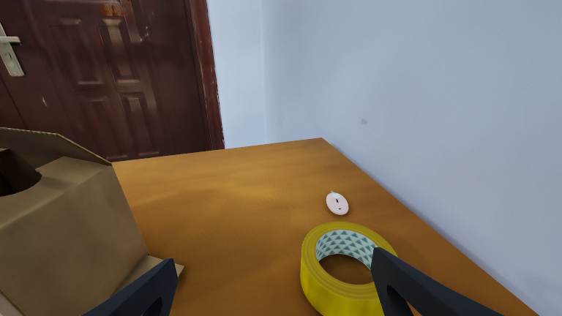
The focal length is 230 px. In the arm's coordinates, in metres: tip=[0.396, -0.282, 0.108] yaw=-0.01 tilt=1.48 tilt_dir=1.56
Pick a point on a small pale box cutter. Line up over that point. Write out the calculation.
Small pale box cutter: pixel (338, 203)
Spot straight below the gripper: below the image
Error right in the image: about 0.112 m
Error up in the image: about 0.249 m
Image right, in the arm's axes = (cos(yaw), sin(yaw)) = (cos(-0.01), sin(-0.01)) = (1.000, -0.010)
Image up, in the arm's axes = (-sin(yaw), cos(yaw)) = (0.010, 1.000)
Move = error right * image right + error up * image up = 0.112 * (1.000, -0.010) + 0.249 * (0.010, 1.000) = (0.114, 0.248) m
New position = tip + move = (0.396, -0.282) + (0.114, 0.248) = (0.510, -0.034) m
Length of the move = sqrt(0.114^2 + 0.248^2) = 0.273 m
Lined up before moving (within 0.02 m)? 0.273 >= 0.02, so no
